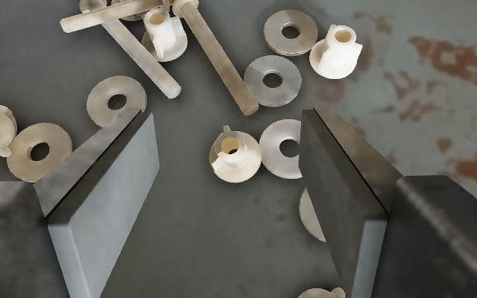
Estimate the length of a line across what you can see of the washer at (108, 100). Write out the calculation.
Physical size ≈ 2.8 cm
Edges: (87, 109), (143, 87)
Apparent size = √((143 − 87)² + (109 − 87)²) = 60 px
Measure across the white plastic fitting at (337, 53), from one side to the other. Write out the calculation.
Physical size ≈ 2.2 cm
Edges: (321, 40), (354, 67)
Apparent size = √((354 − 321)² + (67 − 40)²) = 43 px
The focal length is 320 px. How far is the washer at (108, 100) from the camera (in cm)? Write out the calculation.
Depth = focal length × physical size / apparent size = 320 × 2.8 / 60 = 14.9 cm
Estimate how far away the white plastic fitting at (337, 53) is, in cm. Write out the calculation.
Depth = focal length × physical size / apparent size = 320 × 2.2 / 43 = 16.4 cm
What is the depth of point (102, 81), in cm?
16.2
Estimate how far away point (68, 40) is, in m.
0.175
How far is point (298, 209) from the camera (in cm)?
14.2
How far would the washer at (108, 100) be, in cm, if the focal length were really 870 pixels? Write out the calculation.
Depth = focal length × physical size / apparent size = 870 × 2.8 / 60 = 40.6 cm
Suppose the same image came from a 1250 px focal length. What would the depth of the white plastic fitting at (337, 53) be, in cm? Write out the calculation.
Depth = focal length × physical size / apparent size = 1250 × 2.2 / 43 = 64.0 cm
